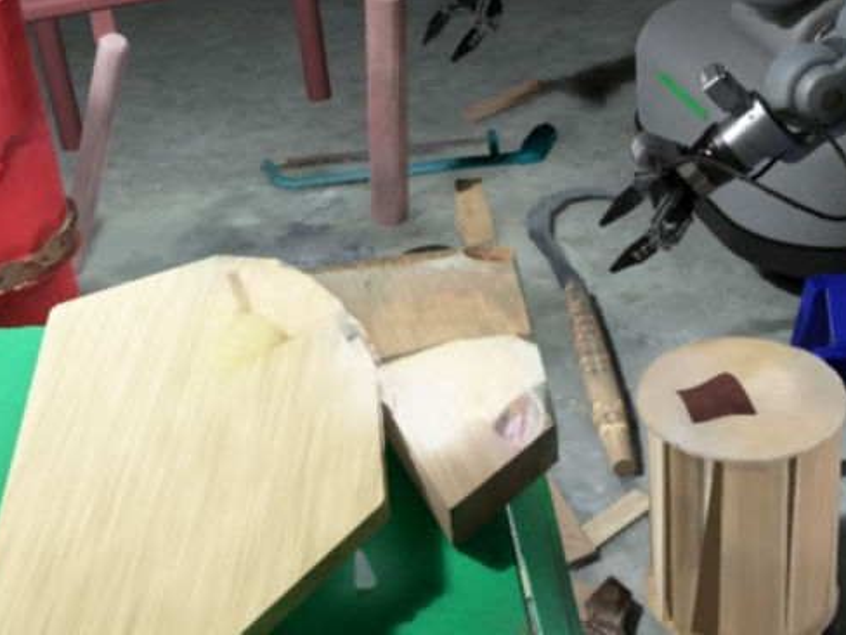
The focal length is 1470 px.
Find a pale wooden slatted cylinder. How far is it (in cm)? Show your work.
Pixel: (727, 573)
Edges: (648, 485), (840, 485)
Size in pixels = 840 - 648 = 192 px
True size ≈ 18.4 cm
Distance from the camera = focal length × true size / size in pixels = 1470 × 18.4 / 192 = 140.9 cm
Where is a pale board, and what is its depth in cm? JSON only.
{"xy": [141, 483], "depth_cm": 88.8}
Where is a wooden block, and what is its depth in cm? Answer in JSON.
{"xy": [468, 380], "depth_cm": 94.8}
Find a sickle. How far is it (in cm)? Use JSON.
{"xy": [583, 333], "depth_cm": 188.2}
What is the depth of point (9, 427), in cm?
100.6
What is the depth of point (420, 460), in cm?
88.2
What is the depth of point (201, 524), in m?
0.846
